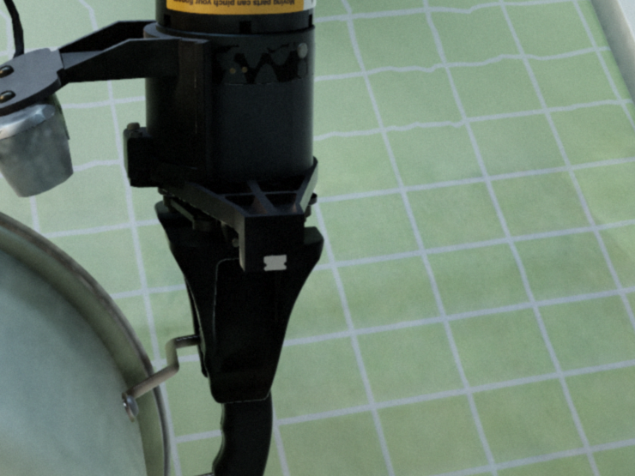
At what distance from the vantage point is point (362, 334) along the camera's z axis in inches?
23.29

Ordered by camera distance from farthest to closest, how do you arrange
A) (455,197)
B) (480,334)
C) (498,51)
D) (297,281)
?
(498,51)
(455,197)
(480,334)
(297,281)

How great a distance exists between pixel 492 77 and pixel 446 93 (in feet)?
0.102

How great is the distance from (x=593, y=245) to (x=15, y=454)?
39.7cm

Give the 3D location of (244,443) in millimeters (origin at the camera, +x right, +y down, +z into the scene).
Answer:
(-29, 81, 477)

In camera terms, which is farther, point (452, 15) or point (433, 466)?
point (452, 15)

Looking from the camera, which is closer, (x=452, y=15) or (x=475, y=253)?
(x=475, y=253)

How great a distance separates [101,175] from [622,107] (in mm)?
295

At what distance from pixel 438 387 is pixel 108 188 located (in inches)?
7.70

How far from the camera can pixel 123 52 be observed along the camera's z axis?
0.403m

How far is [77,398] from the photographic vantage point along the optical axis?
357mm

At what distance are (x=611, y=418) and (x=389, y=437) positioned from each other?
0.358ft

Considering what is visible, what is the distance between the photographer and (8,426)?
12.23 inches

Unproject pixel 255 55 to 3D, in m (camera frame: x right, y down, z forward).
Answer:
(-0.021, -0.062, 0.409)

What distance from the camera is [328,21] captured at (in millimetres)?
700

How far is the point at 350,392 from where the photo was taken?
57.5 centimetres

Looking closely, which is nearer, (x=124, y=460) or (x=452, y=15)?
(x=124, y=460)

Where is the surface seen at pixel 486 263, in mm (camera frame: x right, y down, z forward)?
(87, 13, 622)

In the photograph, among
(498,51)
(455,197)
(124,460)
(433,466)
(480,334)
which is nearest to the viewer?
(124,460)

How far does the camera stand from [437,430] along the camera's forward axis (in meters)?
0.569

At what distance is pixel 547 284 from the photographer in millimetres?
619

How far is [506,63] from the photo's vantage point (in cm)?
69.8

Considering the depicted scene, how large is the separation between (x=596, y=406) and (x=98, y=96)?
305 millimetres
